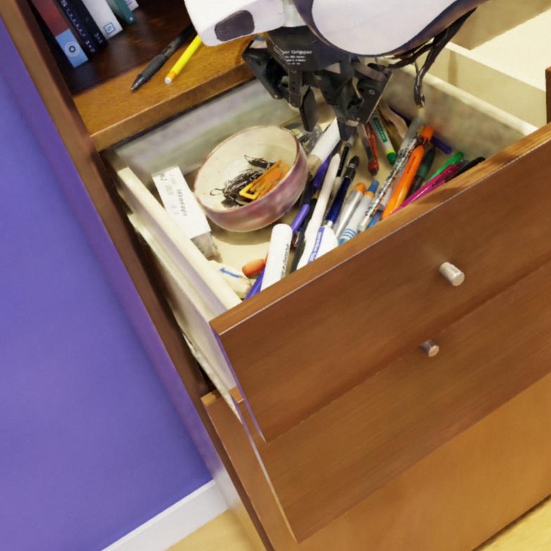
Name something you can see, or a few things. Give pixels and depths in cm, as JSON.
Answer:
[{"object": "white marker", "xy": [326, 146], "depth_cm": 77.5}, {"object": "silver pen", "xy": [345, 213], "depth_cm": 71.2}]

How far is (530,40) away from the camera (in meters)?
0.894

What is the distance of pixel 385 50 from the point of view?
462mm

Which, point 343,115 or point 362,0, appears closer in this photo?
point 362,0

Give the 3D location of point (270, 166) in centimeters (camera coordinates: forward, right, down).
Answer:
(75.4, -0.4, -10.6)

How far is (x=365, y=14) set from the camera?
43.5 cm

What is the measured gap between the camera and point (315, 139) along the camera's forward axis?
821mm

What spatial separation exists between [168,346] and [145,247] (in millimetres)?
116

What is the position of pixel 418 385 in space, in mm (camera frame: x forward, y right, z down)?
(723, 133, 103)

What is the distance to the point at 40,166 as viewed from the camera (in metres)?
1.107

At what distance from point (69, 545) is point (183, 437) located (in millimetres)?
296

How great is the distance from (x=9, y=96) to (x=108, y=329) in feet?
1.410

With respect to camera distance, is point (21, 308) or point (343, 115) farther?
point (21, 308)

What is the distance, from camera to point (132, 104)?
2.414 feet

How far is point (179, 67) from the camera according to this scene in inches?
29.96

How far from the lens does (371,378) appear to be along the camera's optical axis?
683 millimetres

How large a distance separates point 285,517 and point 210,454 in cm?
47.3

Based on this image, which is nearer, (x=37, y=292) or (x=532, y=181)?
(x=532, y=181)
